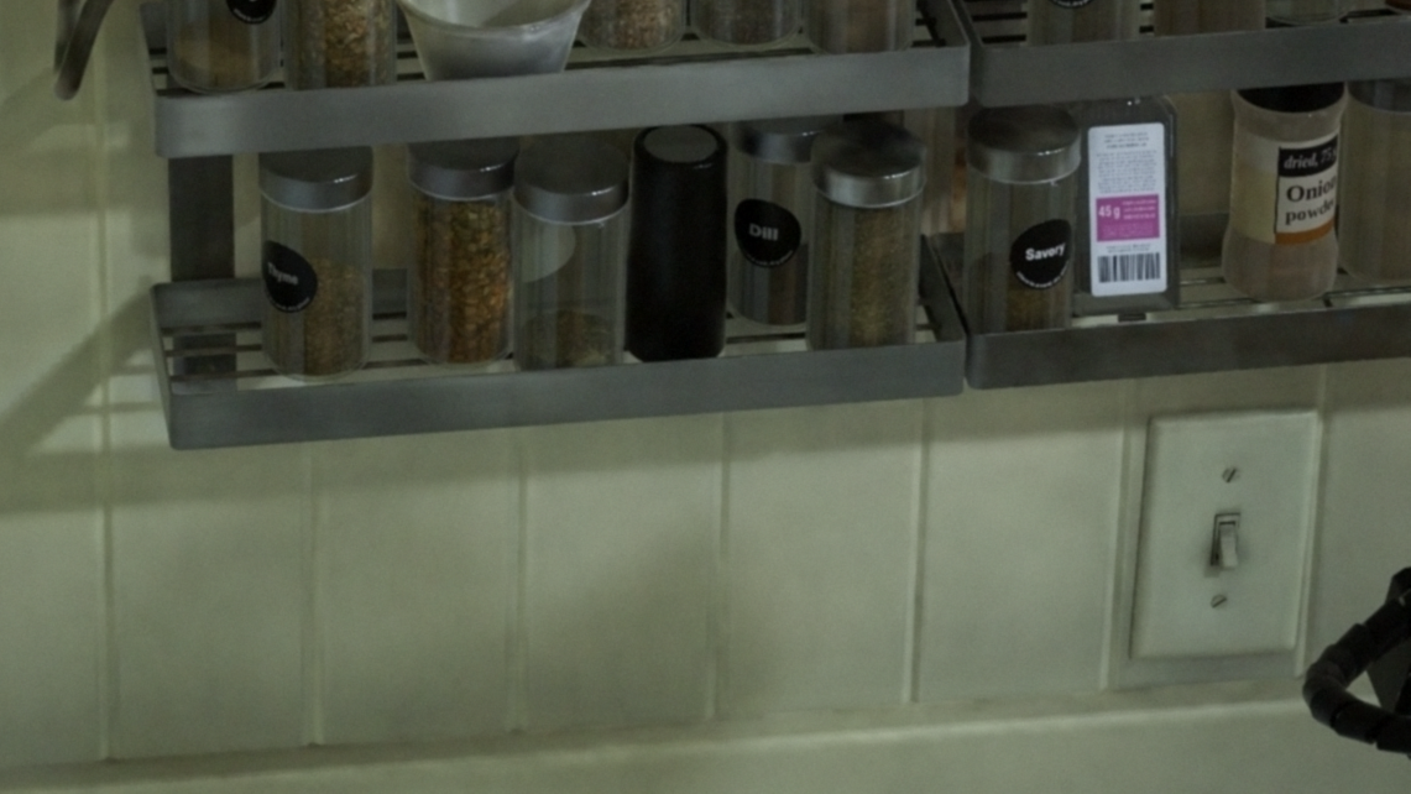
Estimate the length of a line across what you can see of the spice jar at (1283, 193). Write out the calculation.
Physical size ≈ 4.1 cm
Endpoints: (1231, 190), (1335, 196)
Size in the image = √((1335 - 1231)² + (196 - 190)²) = 104 px
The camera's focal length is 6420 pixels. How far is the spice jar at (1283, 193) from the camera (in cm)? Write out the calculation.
Distance from the camera = focal length × physical size / size in the image = 6420 × 4.1 / 104 = 253.1 cm
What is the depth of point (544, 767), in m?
2.640
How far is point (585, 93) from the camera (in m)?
2.420
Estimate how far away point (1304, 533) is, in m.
2.667
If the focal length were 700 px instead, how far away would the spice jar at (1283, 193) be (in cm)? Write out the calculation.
Distance from the camera = focal length × physical size / size in the image = 700 × 4.1 / 104 = 27.6 cm
